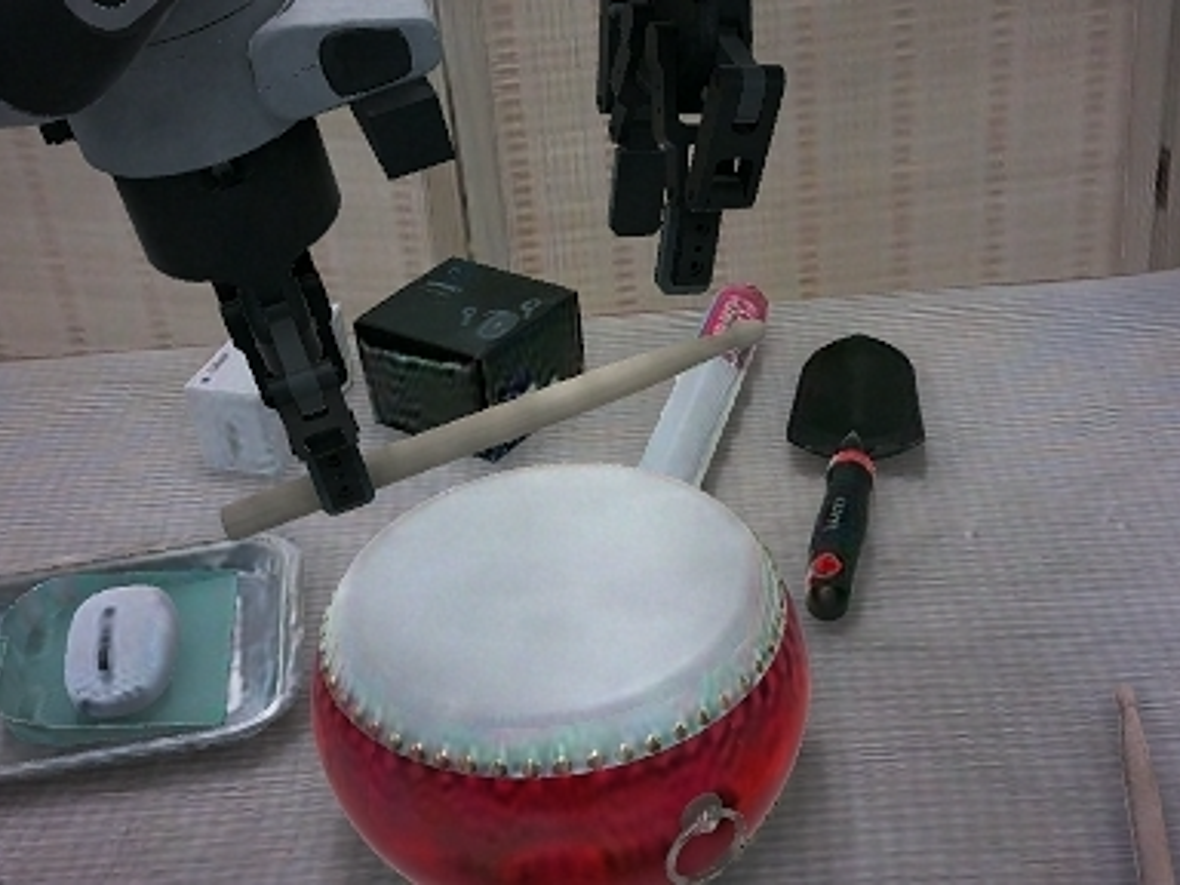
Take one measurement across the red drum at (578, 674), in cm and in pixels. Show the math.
True size ≈ 22.8 cm
Edges: (314, 674), (811, 674)
Size in the image = 811 - 314 = 497 px
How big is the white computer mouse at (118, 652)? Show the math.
True size ≈ 5.8 cm
Edges: (68, 652), (178, 652)
Size in the image = 178 - 68 = 110 px
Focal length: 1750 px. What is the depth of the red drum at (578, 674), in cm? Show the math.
Distance from the camera = focal length * true size / size in the image = 1750 * 22.8 / 497 = 80.3 cm
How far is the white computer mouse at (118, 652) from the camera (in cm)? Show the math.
Distance from the camera = focal length * true size / size in the image = 1750 * 5.8 / 110 = 92.3 cm
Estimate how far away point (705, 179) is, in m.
0.643
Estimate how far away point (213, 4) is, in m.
0.567
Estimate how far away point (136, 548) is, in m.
1.056
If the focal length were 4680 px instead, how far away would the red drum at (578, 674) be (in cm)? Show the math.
Distance from the camera = focal length * true size / size in the image = 4680 * 22.8 / 497 = 214.7 cm
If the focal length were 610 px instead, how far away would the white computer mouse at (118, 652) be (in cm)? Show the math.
Distance from the camera = focal length * true size / size in the image = 610 * 5.8 / 110 = 32.2 cm
